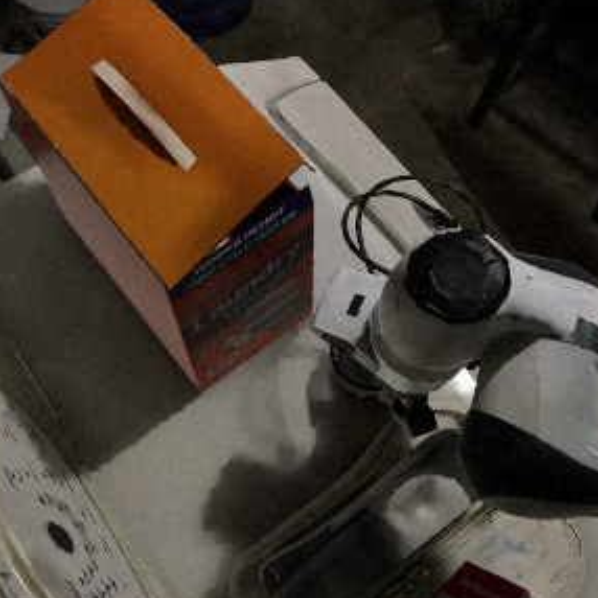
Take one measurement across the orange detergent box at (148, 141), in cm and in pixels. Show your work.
Physical span ~ 39.0 cm
Opposite edges: (58, 25), (292, 326)
Apparent span = sqrt((292 - 58)**2 + (326 - 25)**2) = 381 px
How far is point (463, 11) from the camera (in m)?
2.40
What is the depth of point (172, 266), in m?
0.71
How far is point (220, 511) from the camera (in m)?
0.88
